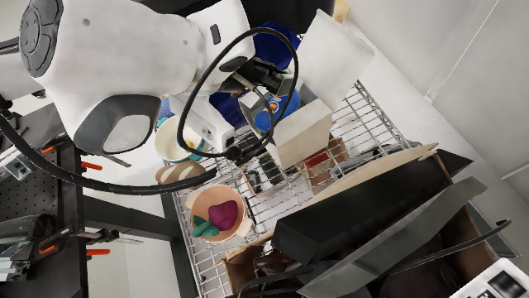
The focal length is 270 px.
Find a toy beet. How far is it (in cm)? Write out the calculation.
Location: (219, 218)
Edges: (195, 226), (238, 213)
Size in pixels = √((238 - 195)² + (226 - 213)²) = 45 px
True size ≈ 9.2 cm
Distance = focal length · true size / size in pixels = 270 · 9.2 / 45 = 55.2 cm
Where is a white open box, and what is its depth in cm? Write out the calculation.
Location: (326, 40)
Edges: (277, 162), (347, 29)
Size in pixels = √((347 - 277)² + (162 - 29)²) = 150 px
True size ≈ 27.2 cm
Distance = focal length · true size / size in pixels = 270 · 27.2 / 150 = 49.0 cm
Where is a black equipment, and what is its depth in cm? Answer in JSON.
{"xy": [338, 222], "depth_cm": 29.8}
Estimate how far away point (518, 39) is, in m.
0.841
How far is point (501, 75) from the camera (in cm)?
95.2
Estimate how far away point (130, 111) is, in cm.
27.1
